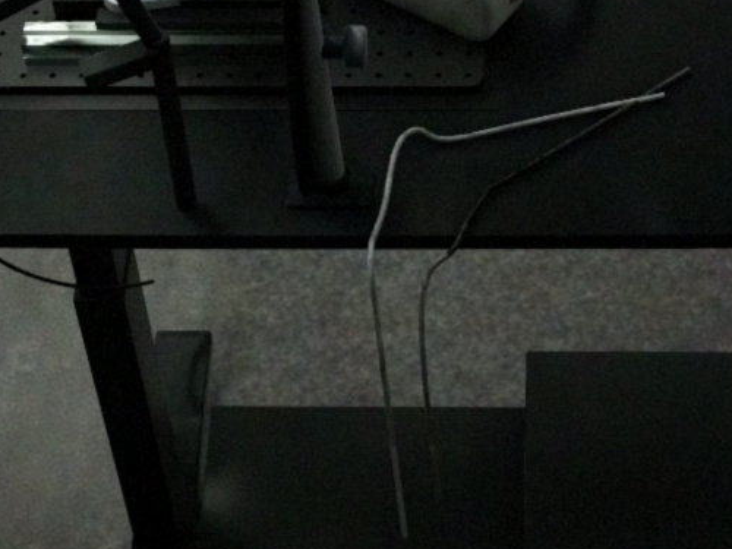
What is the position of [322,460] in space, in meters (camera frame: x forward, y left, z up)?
(2.966, 0.052, -0.226)

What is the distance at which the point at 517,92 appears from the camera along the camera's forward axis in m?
2.067

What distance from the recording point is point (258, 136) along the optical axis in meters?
2.053

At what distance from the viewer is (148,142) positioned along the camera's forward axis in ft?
6.745

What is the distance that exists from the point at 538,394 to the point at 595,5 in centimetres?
85.7

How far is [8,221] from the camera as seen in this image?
2.009m

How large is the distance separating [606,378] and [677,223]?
95.5cm

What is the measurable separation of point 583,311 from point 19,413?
74.7cm

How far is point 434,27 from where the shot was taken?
2105mm

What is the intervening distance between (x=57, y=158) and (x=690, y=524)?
3.372ft

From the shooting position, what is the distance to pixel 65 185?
203.1 centimetres

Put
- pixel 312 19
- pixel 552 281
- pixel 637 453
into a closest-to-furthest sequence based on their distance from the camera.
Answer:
1. pixel 312 19
2. pixel 637 453
3. pixel 552 281

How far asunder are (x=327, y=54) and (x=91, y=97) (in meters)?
0.295

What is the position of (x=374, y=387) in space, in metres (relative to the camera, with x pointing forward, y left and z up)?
(3.154, -0.010, -0.146)

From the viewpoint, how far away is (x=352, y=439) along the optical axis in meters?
2.982

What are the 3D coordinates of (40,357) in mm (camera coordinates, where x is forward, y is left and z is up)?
(3213, 428, -110)

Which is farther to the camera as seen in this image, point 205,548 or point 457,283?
point 457,283

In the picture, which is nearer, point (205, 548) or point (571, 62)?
point (571, 62)

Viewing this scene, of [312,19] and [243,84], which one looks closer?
[312,19]

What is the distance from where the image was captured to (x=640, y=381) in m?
2.901

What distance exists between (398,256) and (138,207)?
51.07 inches

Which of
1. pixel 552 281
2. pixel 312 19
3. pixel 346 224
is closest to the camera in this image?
pixel 312 19

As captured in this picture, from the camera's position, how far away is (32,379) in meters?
3.191
